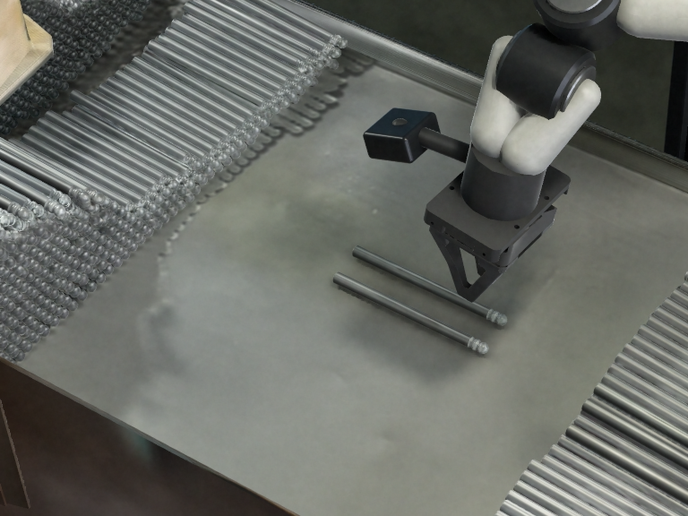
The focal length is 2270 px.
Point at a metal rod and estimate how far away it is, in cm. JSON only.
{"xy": [524, 504], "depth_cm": 152.2}
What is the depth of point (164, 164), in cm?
189.0
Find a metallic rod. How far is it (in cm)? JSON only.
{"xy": [407, 310], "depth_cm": 178.3}
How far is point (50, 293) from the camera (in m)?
1.765
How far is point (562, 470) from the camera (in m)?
1.558
